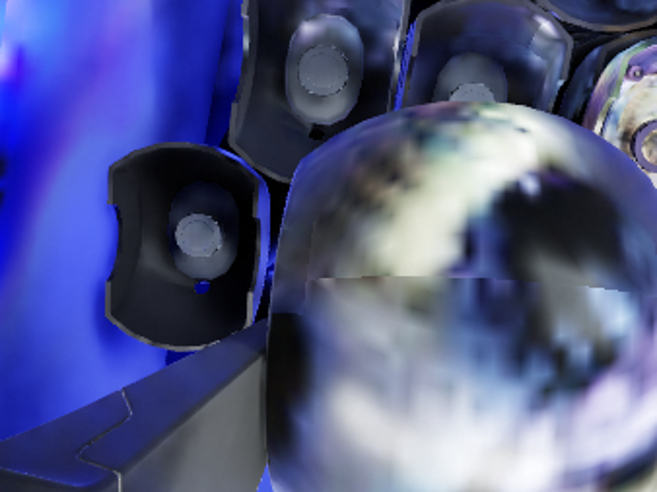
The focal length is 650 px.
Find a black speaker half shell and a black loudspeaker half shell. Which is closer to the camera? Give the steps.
Black speaker half shell: at (444, 327), depth ≈ 7.7 cm
Black loudspeaker half shell: at (308, 0), depth ≈ 25.5 cm
Depths: 7.7 < 25.5
Closer: black speaker half shell
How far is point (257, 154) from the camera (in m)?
0.24
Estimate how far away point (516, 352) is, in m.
0.08
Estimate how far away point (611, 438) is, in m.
0.08
